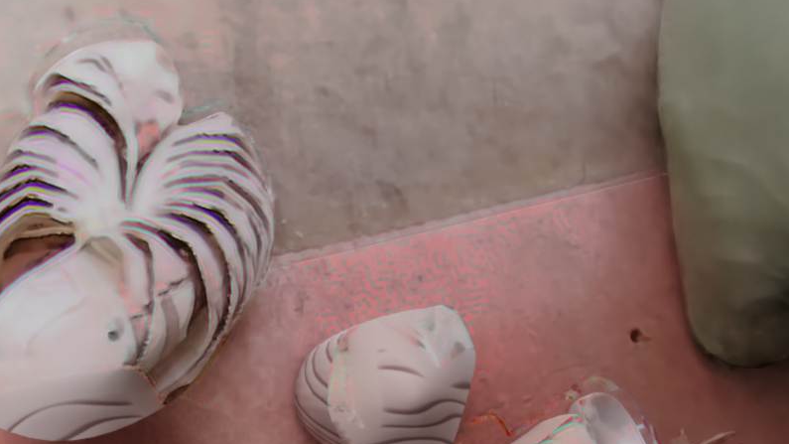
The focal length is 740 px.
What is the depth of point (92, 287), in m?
0.747
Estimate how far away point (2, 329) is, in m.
0.757
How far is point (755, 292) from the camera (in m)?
0.882
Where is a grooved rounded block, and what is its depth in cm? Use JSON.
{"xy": [344, 398], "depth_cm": 75.6}
